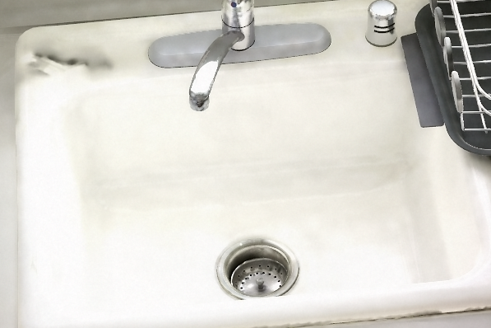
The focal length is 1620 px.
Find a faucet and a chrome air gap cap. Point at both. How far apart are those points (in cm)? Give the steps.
Faucet: at (282, 39), depth: about 225.9 cm
Chrome air gap cap: at (384, 10), depth: about 223.0 cm
Offset across the image: about 14.4 cm
Depth offset = 225.9 - 223.0 = 2.9 cm
Total distance = sqrt(offset across the image^2 + depth offset^2) = sqrt(14.4^2 + 2.9^2) = 14.7 cm
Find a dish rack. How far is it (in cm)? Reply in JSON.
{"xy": [461, 40], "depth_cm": 215.3}
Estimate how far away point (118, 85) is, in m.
2.236
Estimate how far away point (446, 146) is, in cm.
219.3
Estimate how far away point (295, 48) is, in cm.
225.2
